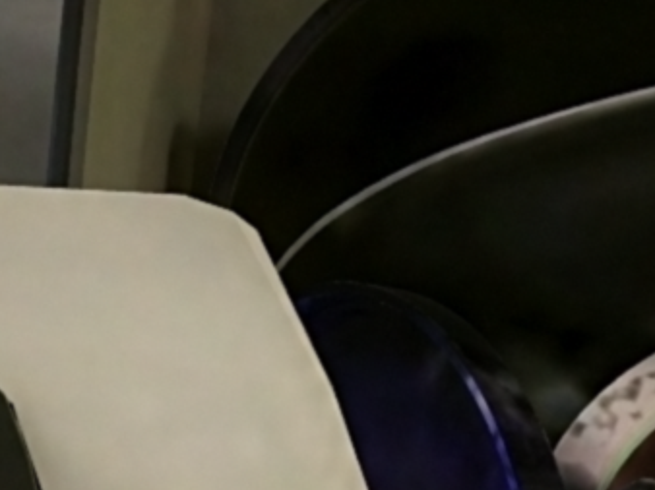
- farther item, point [303, 161] vs point [264, 423]: point [303, 161]
- depth at point [595, 405]: 45.4 cm
- camera-to-point [268, 82] distance: 51.6 cm
- point [345, 275] range from camera: 47.2 cm
